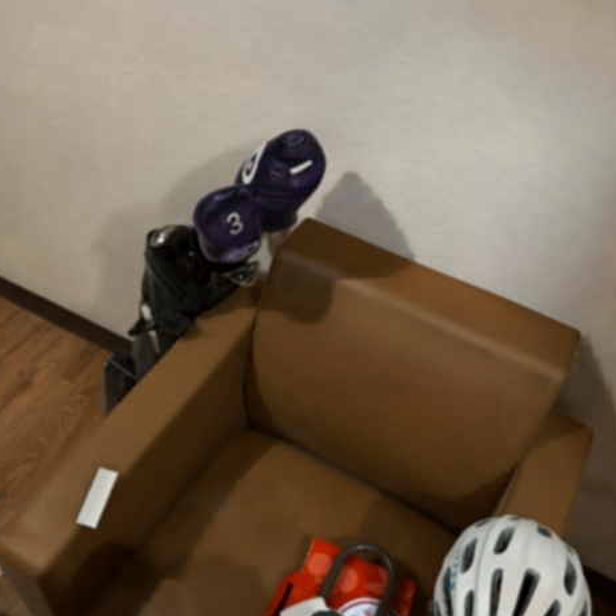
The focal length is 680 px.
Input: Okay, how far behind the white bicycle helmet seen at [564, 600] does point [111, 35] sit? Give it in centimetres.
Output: 38
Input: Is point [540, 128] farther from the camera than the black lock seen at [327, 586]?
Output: no
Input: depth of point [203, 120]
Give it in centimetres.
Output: 130
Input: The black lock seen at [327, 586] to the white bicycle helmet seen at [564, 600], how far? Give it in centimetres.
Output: 41
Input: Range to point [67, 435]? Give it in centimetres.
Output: 193
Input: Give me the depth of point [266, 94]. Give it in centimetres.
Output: 119
